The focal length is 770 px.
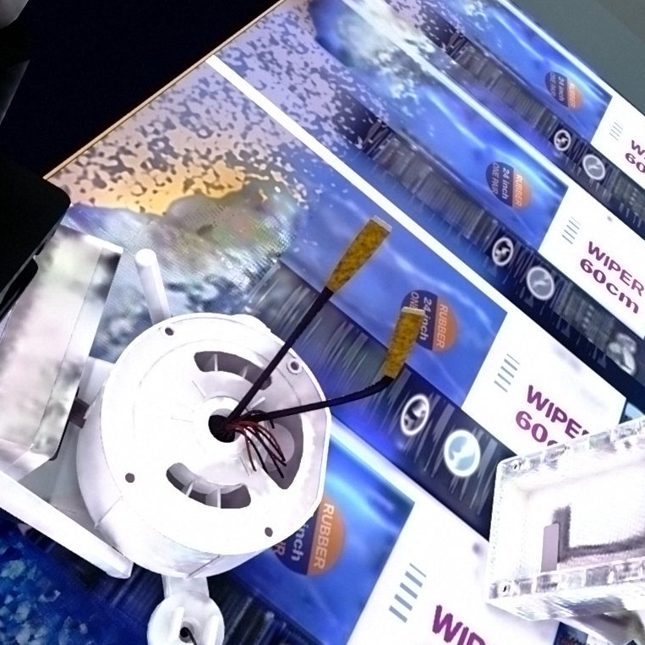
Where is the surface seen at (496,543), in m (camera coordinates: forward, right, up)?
(0.532, 0.118, -0.150)

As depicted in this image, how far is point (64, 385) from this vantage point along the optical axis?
30.7 centimetres

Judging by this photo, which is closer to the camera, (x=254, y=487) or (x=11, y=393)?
(x=11, y=393)

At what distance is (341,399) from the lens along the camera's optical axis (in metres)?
0.39

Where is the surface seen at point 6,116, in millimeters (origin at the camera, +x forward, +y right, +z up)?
(1393, -574, 375)

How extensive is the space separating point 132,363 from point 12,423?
8.2 cm

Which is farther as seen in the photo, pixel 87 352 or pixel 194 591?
pixel 194 591

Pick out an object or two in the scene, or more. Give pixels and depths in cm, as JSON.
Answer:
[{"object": "yellow tipped cable", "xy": [348, 266], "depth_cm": 37.9}]

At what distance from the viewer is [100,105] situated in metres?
1.50

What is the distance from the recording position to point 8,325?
0.31m

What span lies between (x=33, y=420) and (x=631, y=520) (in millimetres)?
362

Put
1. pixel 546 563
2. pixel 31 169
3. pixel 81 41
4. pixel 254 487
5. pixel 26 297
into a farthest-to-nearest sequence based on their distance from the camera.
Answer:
pixel 81 41, pixel 31 169, pixel 546 563, pixel 254 487, pixel 26 297

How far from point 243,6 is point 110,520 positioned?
169.9 centimetres

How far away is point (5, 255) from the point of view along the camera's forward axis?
202mm

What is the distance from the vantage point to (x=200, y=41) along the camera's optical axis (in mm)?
1709

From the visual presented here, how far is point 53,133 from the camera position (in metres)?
1.42

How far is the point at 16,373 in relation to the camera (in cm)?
30.0

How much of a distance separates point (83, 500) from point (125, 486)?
0.06 metres
